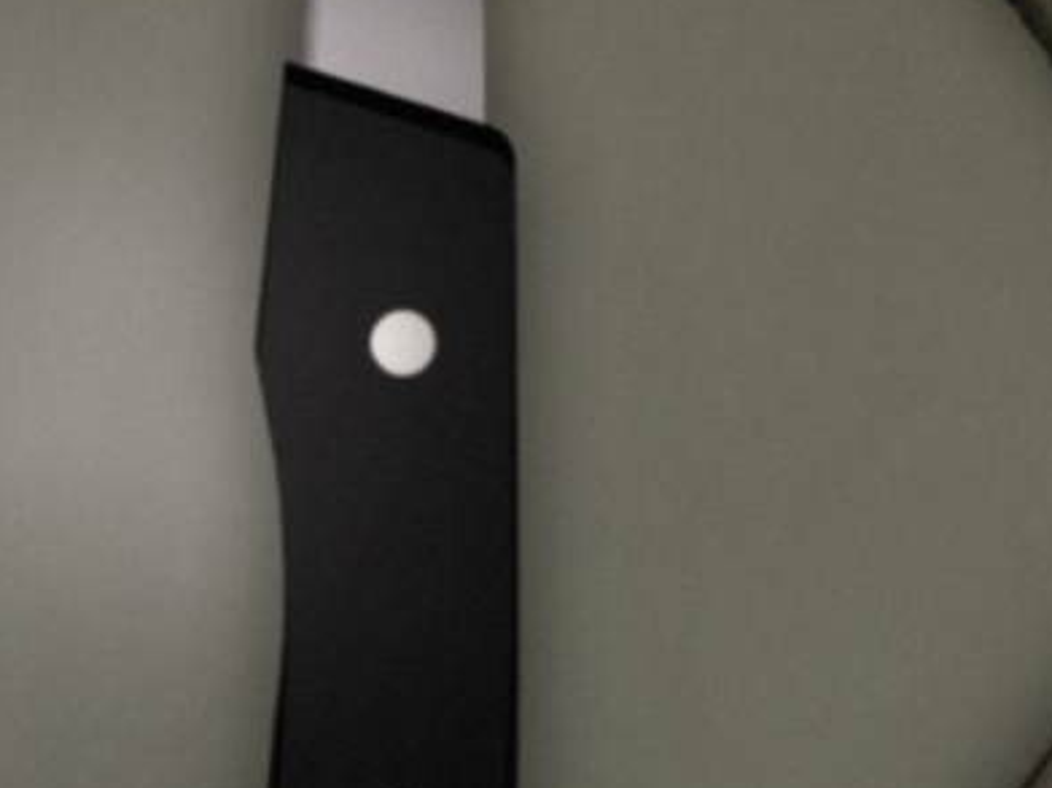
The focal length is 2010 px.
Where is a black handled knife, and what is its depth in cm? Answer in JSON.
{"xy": [380, 6], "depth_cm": 17.2}
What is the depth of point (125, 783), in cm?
18.1
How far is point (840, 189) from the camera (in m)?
0.180
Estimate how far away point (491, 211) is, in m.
0.167
